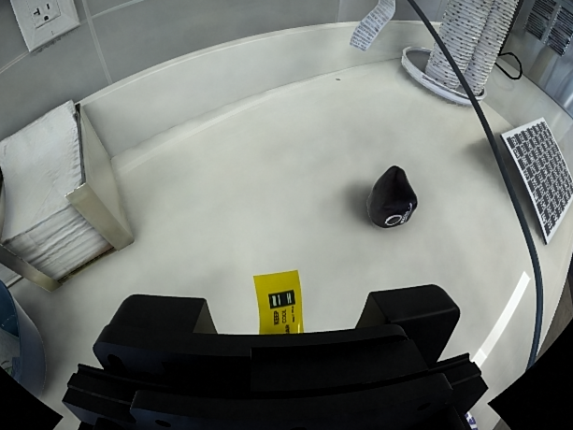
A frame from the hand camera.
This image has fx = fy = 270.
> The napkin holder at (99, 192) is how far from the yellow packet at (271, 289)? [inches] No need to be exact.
7 in
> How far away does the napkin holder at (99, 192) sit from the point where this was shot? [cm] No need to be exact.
21 cm
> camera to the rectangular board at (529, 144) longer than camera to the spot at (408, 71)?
no
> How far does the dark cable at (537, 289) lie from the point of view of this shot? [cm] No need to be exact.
18 cm
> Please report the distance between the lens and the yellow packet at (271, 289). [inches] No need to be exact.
7 in
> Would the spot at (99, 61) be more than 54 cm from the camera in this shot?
no
